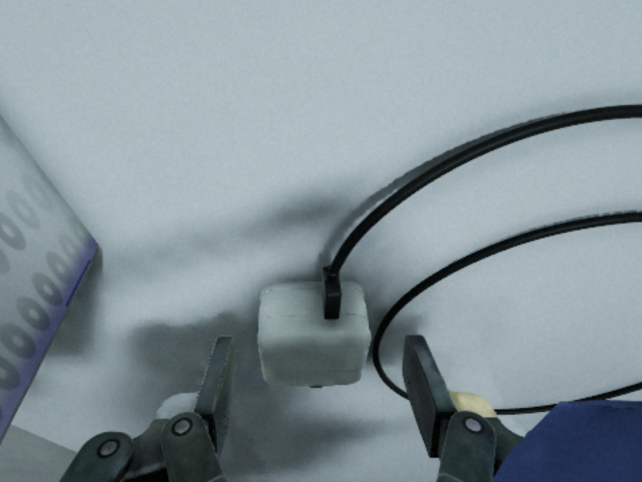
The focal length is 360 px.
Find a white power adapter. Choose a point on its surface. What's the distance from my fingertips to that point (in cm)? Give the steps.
Where the fingertips would meet: pixel (319, 342), depth ~ 15.7 cm
White power adapter: pixel (321, 342), depth ~ 13.8 cm
Forward = object depth - fingertip depth = 13.8 - 15.7 = -1.9 cm
Right of the fingertips ~ 0.0 cm
Down from the fingertips ~ -0.7 cm
Distance = sqrt(forward**2 + right**2 + down**2) = sqrt((-1.9)**2 + 0.0**2 + (-0.7)**2) = 2.0 cm
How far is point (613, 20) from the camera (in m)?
0.091
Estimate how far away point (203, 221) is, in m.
0.133
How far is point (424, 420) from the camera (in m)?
0.123
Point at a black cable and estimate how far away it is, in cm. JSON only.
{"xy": [547, 127], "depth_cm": 10.3}
